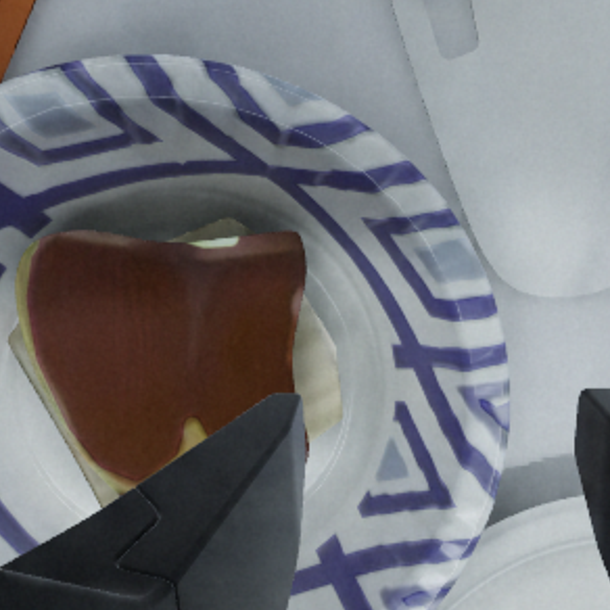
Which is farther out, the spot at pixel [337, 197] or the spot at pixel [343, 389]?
the spot at pixel [343, 389]

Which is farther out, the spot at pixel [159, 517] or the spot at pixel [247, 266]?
the spot at pixel [247, 266]

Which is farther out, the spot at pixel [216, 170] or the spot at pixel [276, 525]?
the spot at pixel [216, 170]

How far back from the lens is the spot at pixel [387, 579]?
about 18.2 cm

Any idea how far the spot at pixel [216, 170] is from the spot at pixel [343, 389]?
about 6.4 cm

